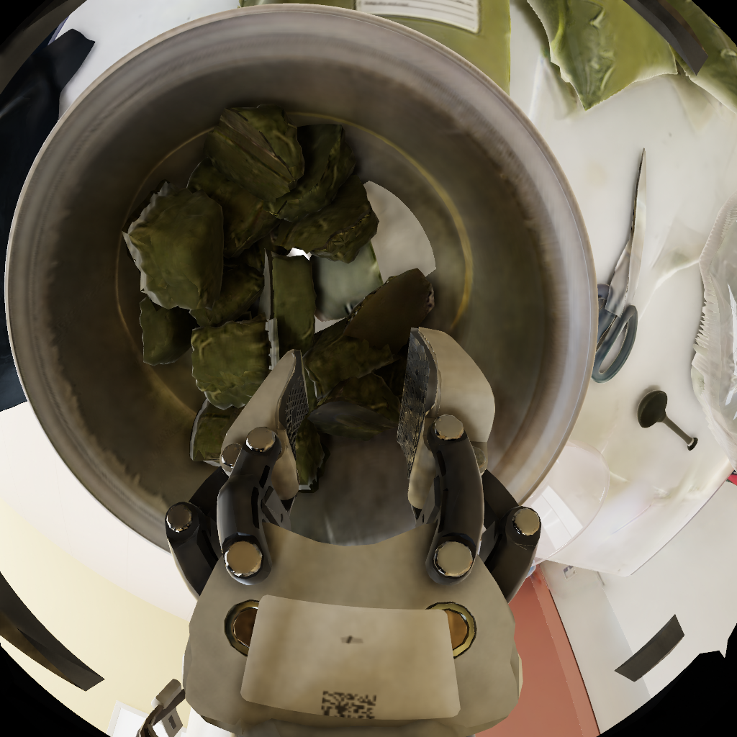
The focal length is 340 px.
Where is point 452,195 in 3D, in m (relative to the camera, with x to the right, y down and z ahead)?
(0.039, -0.081, 0.141)

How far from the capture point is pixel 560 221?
8.2 centimetres

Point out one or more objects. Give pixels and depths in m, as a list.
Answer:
- dark green chunks (260, 154): 0.119 m
- scissors (634, 245): 0.188 m

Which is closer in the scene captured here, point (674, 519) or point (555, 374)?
point (555, 374)

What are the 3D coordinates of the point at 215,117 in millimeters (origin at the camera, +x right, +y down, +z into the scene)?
(-67, -109, 108)

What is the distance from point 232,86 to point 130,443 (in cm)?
18.1

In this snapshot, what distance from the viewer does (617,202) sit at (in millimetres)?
186

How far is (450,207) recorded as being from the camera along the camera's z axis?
158 mm

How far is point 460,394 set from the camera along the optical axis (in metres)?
0.087

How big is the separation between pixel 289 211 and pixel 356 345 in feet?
0.264

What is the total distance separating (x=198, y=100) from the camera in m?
0.087

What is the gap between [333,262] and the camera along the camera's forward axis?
0.625 feet

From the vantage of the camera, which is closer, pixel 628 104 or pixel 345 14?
pixel 345 14

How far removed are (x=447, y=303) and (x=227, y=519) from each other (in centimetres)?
18.4

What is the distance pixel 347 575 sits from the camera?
0.061m

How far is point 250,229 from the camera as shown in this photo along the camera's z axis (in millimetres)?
156

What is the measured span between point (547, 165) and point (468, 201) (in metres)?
0.059

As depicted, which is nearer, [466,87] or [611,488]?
[466,87]
